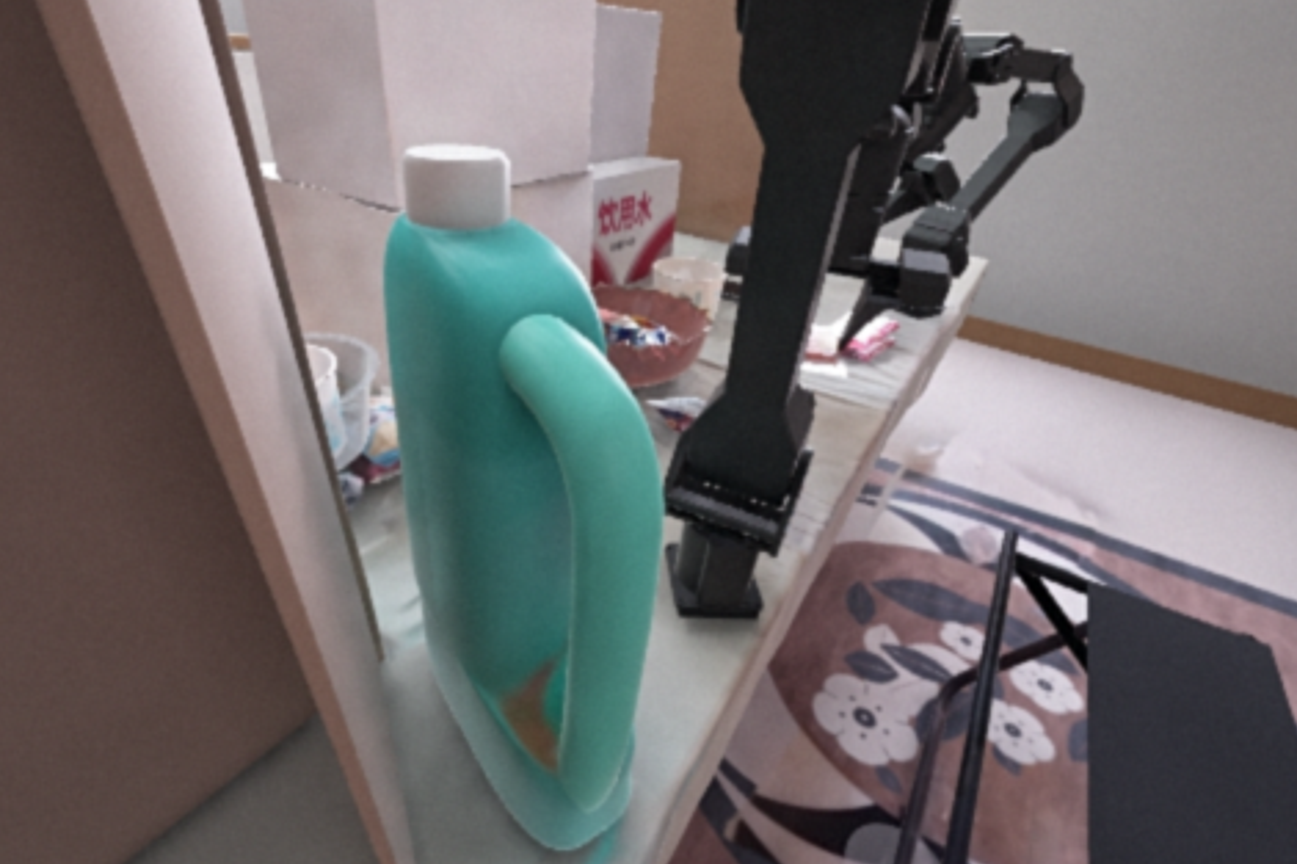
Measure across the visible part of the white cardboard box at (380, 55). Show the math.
Actual size ≈ 36.3 cm
Opposite edges: (251, 55), (592, 55)
Size in pixels = 592 − 251 = 341 px
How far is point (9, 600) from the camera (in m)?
0.216
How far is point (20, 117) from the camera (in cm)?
17.3
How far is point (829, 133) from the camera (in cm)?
26.8
